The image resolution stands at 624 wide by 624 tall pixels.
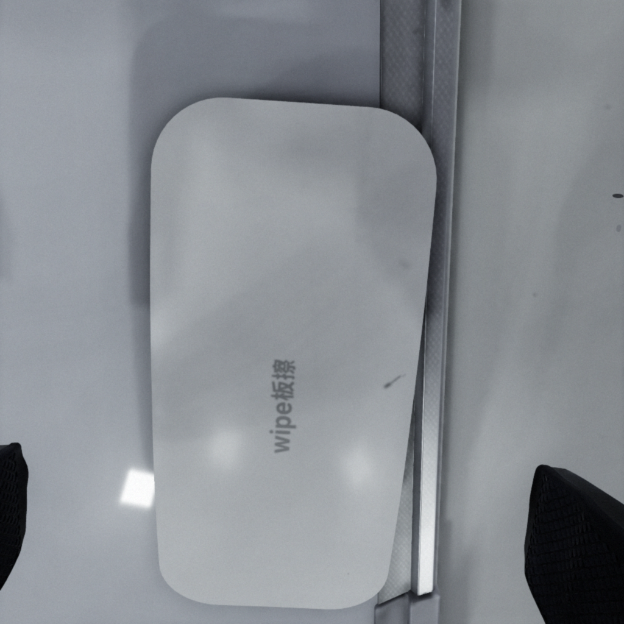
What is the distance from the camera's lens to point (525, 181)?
15.9 centimetres

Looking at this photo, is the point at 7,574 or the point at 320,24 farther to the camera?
the point at 320,24

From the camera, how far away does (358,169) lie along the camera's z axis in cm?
11.9

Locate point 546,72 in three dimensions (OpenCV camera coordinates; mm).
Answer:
(62, -63, 151)

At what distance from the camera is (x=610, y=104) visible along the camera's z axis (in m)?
0.153

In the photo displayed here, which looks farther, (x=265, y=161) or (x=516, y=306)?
(x=516, y=306)

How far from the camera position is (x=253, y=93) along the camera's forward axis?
138 mm

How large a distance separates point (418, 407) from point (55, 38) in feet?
0.426

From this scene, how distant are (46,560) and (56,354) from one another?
0.069m

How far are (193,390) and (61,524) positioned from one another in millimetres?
81

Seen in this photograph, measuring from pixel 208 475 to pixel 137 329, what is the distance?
45mm

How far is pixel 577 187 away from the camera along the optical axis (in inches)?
6.29

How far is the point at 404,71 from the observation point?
0.447ft

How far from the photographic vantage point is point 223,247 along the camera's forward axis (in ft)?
0.395

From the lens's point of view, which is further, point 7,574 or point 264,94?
point 264,94

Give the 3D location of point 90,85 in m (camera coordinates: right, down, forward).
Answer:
(-0.053, -0.054, 0.137)

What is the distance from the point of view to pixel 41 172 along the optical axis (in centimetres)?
14.3
